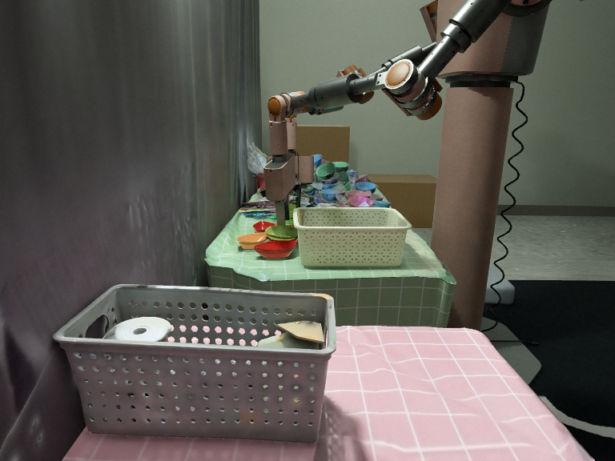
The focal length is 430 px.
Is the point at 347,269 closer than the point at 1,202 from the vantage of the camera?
No

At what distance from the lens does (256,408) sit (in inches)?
18.23

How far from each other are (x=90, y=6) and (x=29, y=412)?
0.449 meters

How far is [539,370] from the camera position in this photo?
127.2 centimetres

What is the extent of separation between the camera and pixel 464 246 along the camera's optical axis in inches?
48.67

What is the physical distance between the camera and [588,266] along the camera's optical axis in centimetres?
219.1

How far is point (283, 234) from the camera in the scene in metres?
1.198

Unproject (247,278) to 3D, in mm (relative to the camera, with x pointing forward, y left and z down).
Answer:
(970, 136, 107)

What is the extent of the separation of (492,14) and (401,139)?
2.328 metres

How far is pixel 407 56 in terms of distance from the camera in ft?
4.839

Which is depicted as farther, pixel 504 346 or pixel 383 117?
pixel 383 117

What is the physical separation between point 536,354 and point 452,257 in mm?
452

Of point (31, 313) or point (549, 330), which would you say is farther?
point (549, 330)

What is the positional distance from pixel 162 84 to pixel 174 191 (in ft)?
0.642

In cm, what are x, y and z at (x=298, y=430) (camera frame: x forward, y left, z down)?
(47.1, 1.0, 21.8)

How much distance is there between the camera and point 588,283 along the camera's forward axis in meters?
1.946

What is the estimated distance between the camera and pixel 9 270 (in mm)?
379
